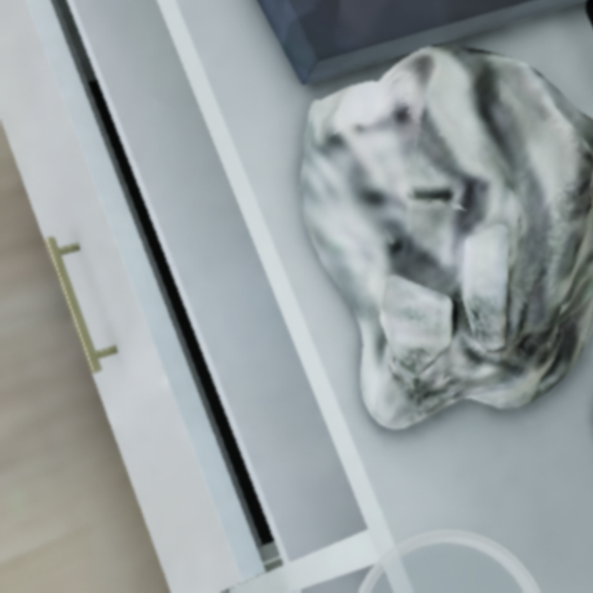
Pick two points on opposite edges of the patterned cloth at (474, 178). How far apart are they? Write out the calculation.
Actual span ≈ 21.8 cm
Opposite edges: (430, 46), (546, 393)
Span in pixels = √((546 − 430)² + (393 − 46)²) = 366 px
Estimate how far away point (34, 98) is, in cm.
102.7
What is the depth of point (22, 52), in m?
1.017
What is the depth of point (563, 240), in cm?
64.3
